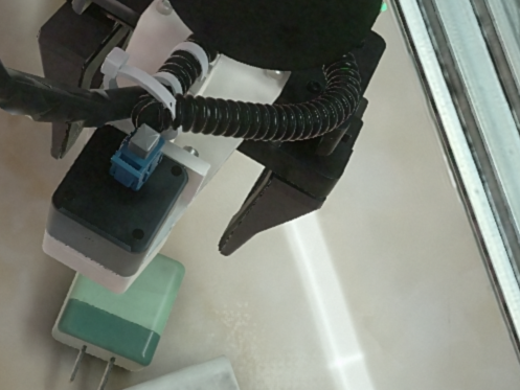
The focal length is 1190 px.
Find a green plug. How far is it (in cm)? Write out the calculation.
Pixel: (127, 316)
Edges: (66, 299), (161, 337)
Apparent size = sqrt((161 - 66)^2 + (337 - 299)^2) = 102 px
True size ≈ 4.2 cm
Depth = focal length * true size / apparent size = 1190 * 4.2 / 102 = 49.0 cm
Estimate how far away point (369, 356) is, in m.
0.537
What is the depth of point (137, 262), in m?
0.340
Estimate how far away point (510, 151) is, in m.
0.594
